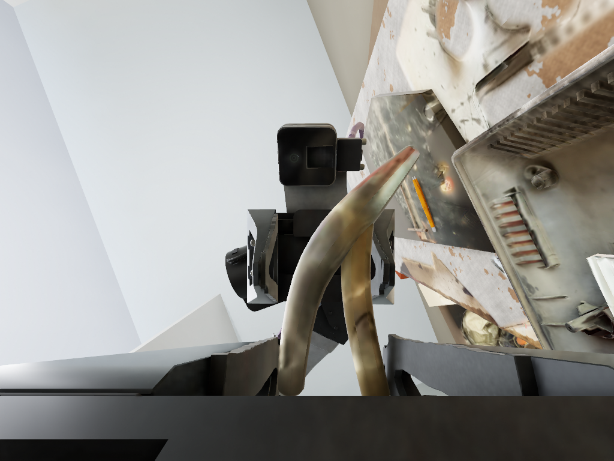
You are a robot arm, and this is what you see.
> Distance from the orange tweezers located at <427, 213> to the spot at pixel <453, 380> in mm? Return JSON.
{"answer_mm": 447}
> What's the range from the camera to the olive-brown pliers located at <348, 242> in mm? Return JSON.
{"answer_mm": 85}
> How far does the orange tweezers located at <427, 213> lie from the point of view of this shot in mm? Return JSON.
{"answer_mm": 459}
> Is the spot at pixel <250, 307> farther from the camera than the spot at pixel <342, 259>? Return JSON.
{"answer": true}
